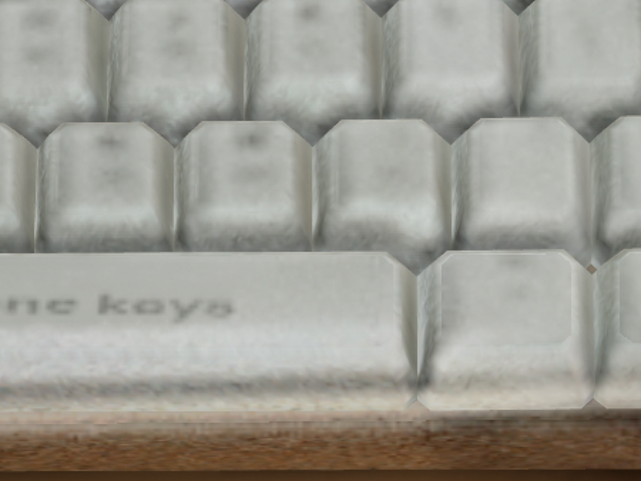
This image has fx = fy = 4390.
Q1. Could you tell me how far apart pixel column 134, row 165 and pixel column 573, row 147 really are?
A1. Just about 6.0 cm.

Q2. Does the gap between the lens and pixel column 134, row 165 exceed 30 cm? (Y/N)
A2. Y

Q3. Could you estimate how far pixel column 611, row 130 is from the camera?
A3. That's 60.2 cm.

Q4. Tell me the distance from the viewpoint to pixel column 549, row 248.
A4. It's 60.1 cm away.

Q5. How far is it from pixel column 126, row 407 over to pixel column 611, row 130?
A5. 7.7 cm or so.

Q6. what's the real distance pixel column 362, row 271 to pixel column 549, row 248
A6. ~2.7 cm

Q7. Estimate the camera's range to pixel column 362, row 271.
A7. Around 59.5 cm.

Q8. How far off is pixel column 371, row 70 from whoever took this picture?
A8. 61.0 cm.

